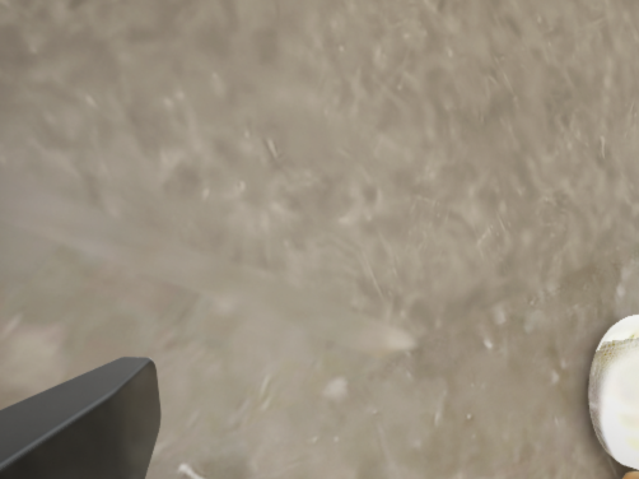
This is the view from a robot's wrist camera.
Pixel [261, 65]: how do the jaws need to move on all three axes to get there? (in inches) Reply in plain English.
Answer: For the tool tip to get to pixel [261, 65], move it 2.5 inches left, 0.7 inches up and 8.4 inches forward.
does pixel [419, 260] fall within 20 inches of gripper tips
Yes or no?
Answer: Yes.
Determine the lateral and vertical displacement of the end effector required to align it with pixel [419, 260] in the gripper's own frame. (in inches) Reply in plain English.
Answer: In gripper coordinates, pointing the fingers straight at pixel [419, 260] calls for a shift of 0.3 inches left and 2.5 inches down.
